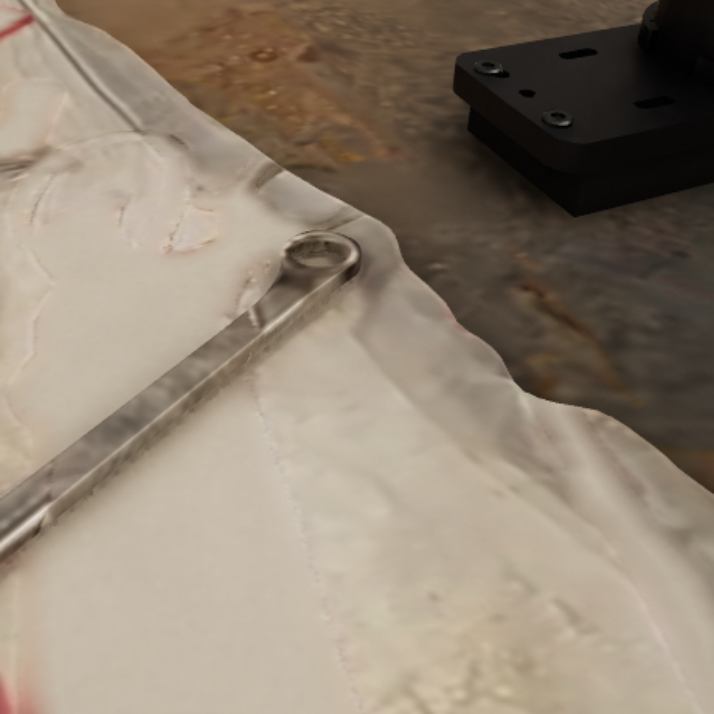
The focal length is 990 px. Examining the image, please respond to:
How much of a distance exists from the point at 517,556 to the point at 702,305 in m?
0.12

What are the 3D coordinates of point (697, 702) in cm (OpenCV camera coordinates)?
(5.8, 5.9, 17.2)

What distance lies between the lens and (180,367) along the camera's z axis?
0.23m

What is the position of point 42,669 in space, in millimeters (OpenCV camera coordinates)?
(-55, 55, 177)

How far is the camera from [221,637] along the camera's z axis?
0.18 m

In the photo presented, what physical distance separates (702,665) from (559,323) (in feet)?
0.36

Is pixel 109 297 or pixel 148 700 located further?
pixel 109 297

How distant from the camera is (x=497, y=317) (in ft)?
0.88

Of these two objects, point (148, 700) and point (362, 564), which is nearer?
point (148, 700)

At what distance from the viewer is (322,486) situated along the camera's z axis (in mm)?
210

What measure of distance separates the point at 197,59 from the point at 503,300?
0.591 feet

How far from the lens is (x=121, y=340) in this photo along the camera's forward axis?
0.25m

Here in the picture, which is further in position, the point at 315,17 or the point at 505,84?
the point at 315,17

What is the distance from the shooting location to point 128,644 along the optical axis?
0.595 ft

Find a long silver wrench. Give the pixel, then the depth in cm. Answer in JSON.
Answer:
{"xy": [188, 387], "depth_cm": 22.2}

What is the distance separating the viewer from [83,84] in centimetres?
34.7

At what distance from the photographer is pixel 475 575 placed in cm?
19.3

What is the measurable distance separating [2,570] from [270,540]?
51 millimetres
